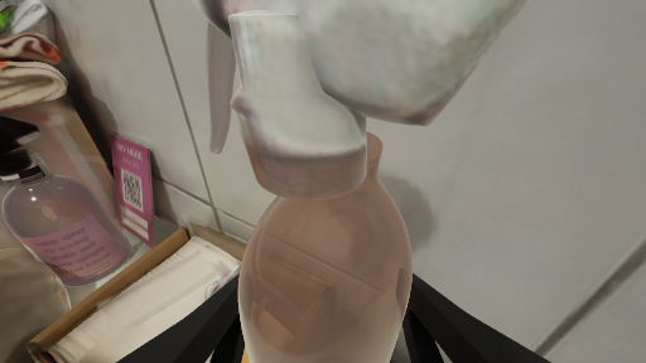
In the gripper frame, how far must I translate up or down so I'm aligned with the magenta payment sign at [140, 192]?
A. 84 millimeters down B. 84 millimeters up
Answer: A
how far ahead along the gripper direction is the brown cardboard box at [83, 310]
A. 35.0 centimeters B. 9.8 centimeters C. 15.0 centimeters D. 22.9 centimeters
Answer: B
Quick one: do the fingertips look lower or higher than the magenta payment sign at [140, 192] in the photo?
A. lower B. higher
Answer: A
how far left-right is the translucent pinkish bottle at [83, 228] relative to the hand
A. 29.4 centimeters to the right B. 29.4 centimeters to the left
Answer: B
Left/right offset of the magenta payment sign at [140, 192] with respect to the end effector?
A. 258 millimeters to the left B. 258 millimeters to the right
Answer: A
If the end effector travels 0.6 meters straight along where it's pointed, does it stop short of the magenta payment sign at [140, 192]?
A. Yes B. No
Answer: B
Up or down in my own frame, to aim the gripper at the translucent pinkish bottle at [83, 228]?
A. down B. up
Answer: A
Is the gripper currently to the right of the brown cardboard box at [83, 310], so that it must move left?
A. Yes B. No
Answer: A
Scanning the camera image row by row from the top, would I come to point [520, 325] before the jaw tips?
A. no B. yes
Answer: A
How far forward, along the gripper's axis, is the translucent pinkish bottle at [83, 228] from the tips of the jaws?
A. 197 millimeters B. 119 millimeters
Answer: A
